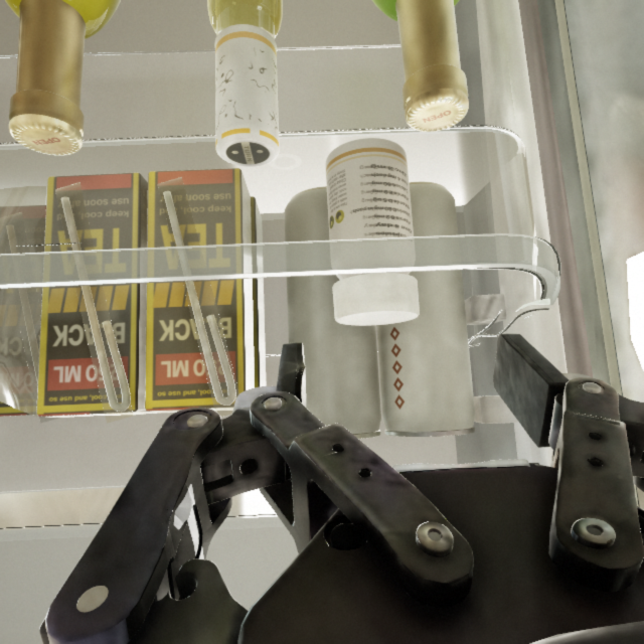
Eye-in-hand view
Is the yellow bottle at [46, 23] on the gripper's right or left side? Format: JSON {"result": "left"}
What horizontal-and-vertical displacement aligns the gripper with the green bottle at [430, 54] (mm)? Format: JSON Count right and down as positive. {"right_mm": 24, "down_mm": -109}
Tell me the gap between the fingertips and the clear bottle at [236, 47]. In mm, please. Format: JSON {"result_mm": 153}
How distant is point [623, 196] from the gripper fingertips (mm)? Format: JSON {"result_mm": 312}
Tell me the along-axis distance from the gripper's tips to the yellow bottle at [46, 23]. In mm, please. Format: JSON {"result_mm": 95}
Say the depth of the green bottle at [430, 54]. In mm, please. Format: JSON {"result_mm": 208}
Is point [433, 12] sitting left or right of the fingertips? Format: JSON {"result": "right"}
